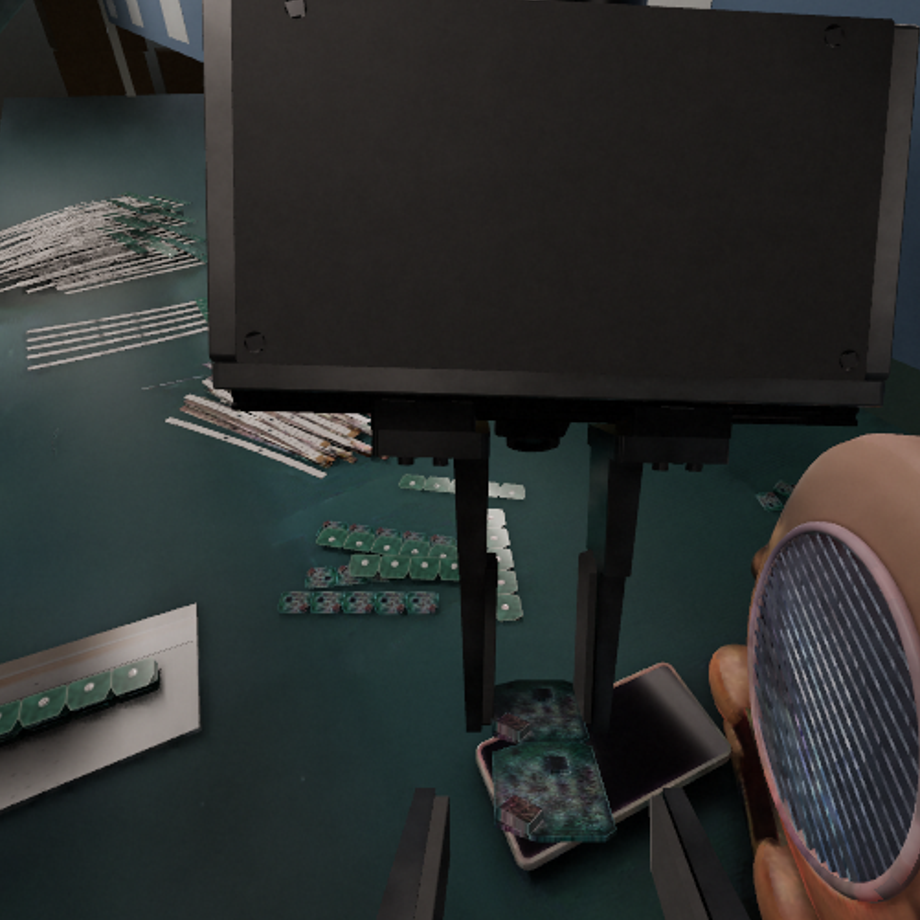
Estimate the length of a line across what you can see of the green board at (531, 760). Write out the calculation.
Real size ≈ 2.4 cm
Opposite edges: (492, 762), (594, 759)
Size in the image = √((594 - 492)² + (762 - 759)²) = 102 px
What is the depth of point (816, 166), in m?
0.12
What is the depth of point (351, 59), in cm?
11.9
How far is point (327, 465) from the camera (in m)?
0.68
